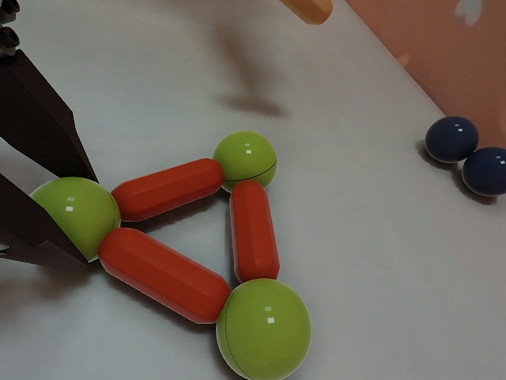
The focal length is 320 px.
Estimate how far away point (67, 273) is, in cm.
13.1
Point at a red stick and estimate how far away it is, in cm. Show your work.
Position in the image: (149, 193)
Opposite edges: (117, 206), (222, 171)
Span in the image = sqrt((222 - 117)^2 + (206 - 171)^2) = 111 px
Actual span: about 4.9 cm
Depth = focal length * actual span / span in the image = 320 * 4.9 / 111 = 14.1 cm
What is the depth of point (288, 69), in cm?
29.0
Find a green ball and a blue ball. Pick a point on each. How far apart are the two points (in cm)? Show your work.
Green ball: at (270, 312), depth: about 10.5 cm
Blue ball: at (445, 133), depth: about 22.9 cm
Difference across the image: about 15.2 cm
Depth difference = 22.9 - 10.5 = 12.4 cm
Total distance = sqrt(difference across the image^2 + depth difference^2) = sqrt(15.2^2 + 12.4^2) = 19.6 cm
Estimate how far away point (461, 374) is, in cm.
14.3
